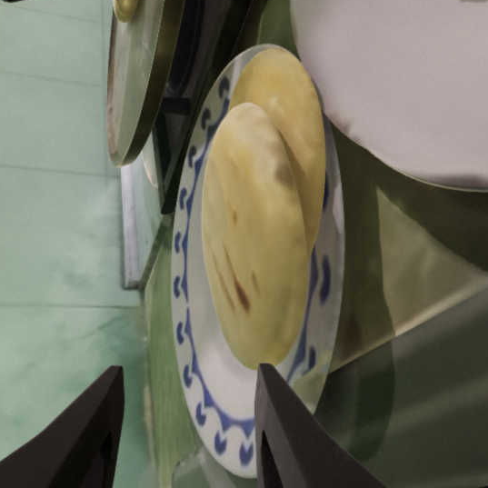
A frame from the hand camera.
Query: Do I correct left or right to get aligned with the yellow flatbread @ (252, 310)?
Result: right
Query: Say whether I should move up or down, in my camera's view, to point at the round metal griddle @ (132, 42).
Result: up
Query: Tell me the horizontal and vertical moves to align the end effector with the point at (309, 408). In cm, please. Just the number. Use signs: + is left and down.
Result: [-4.0, +4.4]
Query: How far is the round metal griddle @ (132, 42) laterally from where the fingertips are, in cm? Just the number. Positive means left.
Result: +7.1
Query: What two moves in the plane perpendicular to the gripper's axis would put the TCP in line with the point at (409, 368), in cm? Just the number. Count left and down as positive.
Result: [-6.4, +1.4]
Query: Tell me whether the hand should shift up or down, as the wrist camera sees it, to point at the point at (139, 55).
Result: up
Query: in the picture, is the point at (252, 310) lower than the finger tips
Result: no
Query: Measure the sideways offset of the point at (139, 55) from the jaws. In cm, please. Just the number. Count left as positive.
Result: +5.7
